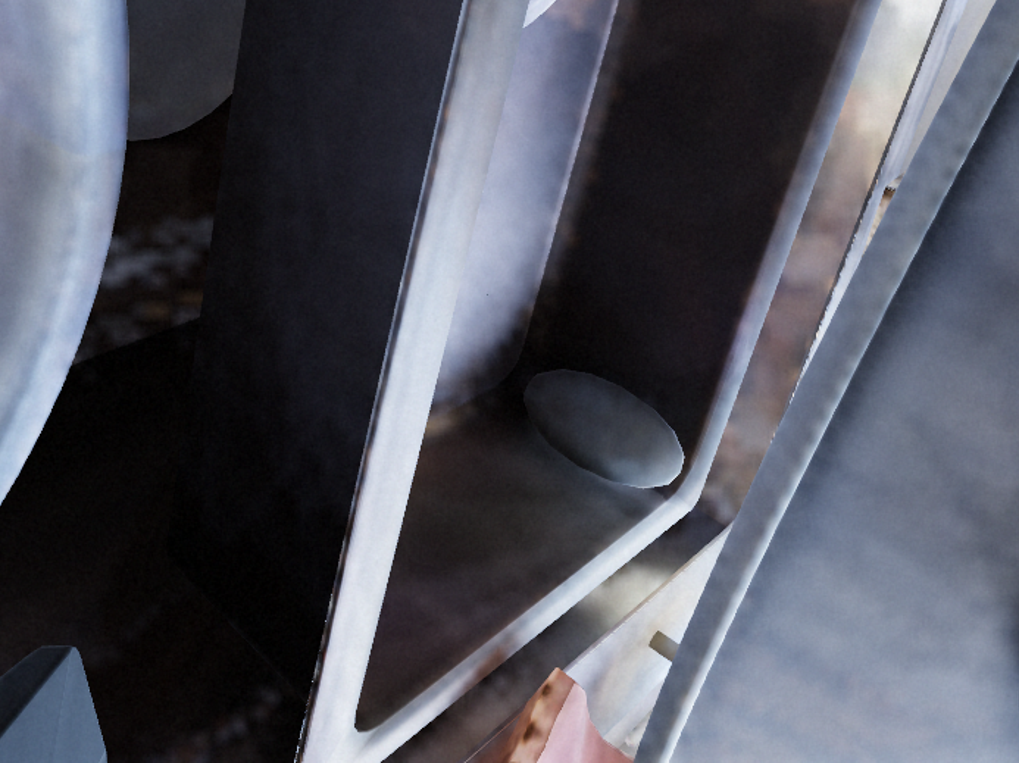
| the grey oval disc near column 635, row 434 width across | 3.4 cm |
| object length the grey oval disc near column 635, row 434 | 6.9 cm |
